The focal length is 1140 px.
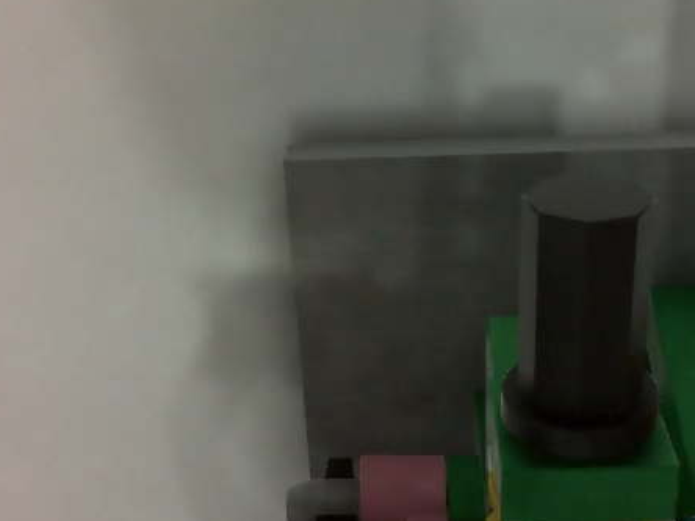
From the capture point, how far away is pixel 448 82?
244 mm

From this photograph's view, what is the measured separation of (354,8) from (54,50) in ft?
0.211

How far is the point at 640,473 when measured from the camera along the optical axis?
0.152 metres

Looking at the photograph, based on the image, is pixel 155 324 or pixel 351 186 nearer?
pixel 351 186

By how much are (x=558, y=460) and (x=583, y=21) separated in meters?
0.115

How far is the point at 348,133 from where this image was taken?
0.250 meters

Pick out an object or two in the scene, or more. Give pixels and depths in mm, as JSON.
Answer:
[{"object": "shaft", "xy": [554, 379], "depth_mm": 151}]

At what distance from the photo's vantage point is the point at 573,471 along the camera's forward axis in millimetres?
152

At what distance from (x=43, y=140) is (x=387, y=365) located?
0.300 ft

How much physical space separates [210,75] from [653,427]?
0.430 feet

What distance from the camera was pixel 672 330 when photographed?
241mm

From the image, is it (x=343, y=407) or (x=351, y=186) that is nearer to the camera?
(x=351, y=186)

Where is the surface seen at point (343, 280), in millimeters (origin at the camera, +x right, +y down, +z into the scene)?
(-1, 5, 253)

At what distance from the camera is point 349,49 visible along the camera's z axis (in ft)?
0.794

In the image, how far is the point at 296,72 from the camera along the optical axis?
245mm

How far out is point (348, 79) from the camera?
0.245 meters

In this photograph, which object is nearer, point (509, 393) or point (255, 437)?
point (509, 393)

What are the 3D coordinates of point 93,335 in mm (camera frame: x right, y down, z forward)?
(-61, 18, 275)
